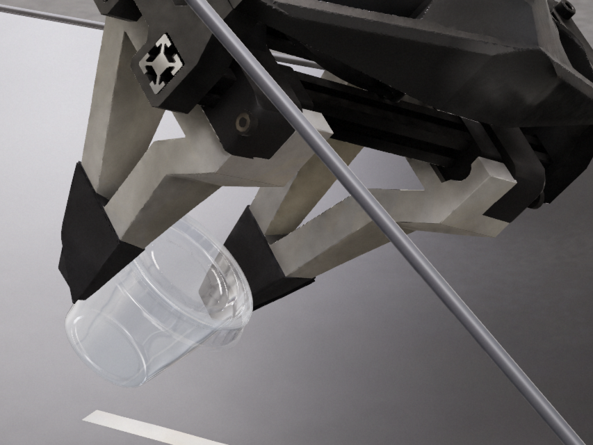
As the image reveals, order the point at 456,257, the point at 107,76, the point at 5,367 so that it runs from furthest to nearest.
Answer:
the point at 456,257, the point at 5,367, the point at 107,76

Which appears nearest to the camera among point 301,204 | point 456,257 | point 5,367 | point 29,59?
point 301,204

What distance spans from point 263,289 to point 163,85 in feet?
0.391

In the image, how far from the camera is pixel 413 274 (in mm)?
1012

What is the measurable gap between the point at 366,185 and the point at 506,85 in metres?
0.471

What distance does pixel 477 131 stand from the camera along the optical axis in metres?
0.669

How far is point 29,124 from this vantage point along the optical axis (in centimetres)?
116.5

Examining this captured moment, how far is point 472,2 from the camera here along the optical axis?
60.9cm

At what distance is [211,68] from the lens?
0.586 meters

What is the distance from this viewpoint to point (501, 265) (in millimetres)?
1016

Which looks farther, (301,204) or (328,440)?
(328,440)

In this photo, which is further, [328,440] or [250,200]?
[250,200]

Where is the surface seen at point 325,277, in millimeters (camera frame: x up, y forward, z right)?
(-21, 1012, 11)

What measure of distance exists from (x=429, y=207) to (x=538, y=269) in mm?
349

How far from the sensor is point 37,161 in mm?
1127

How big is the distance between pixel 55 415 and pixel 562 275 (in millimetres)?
208

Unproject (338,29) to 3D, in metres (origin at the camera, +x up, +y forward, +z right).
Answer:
(0.043, 0.589, 0.009)

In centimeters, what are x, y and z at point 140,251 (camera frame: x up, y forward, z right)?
(-0.7, 65.3, -3.8)

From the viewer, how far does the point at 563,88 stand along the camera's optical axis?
63.6cm

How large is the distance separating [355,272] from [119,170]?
36.9 centimetres

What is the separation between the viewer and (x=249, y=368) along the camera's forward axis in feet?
3.106

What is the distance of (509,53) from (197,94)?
74mm

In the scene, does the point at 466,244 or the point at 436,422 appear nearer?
the point at 436,422
